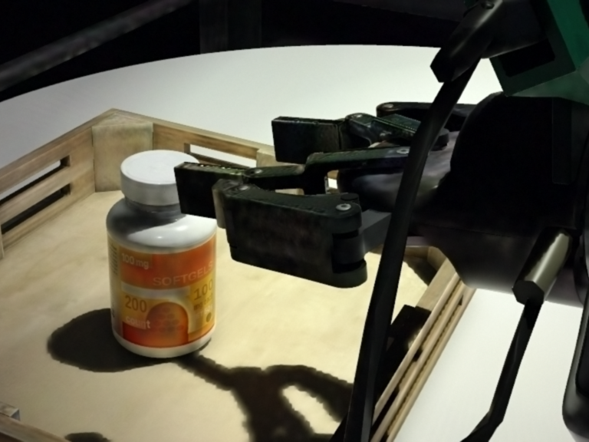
> At what distance from the camera does the white bottle located at column 168, row 321 appear in m?
0.465
> Is the spot at pixel column 294, row 363 less than 0.8 m out from the lens? Answer yes or no.
Yes.
> The spot at pixel column 166, row 440 is how far from the camera in m?
0.425
